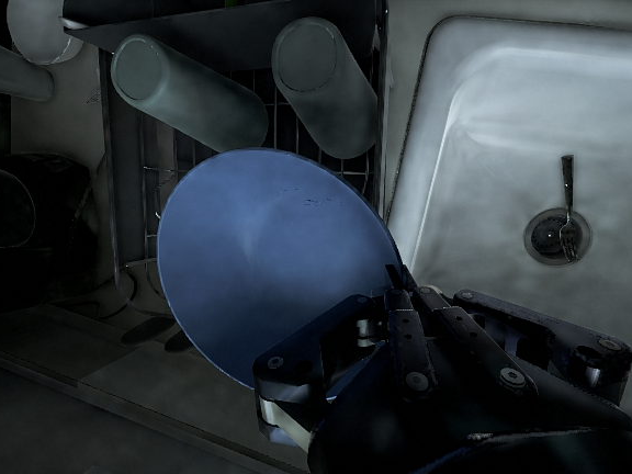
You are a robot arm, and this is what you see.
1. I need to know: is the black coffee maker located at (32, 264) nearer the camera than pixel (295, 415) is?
nope
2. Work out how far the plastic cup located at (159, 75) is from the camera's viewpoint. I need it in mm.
226 mm
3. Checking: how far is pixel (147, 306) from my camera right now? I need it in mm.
508 mm
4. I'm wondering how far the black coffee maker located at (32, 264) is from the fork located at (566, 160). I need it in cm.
90.0 cm
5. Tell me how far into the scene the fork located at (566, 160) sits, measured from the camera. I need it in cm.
39.2 cm
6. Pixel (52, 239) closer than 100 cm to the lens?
yep
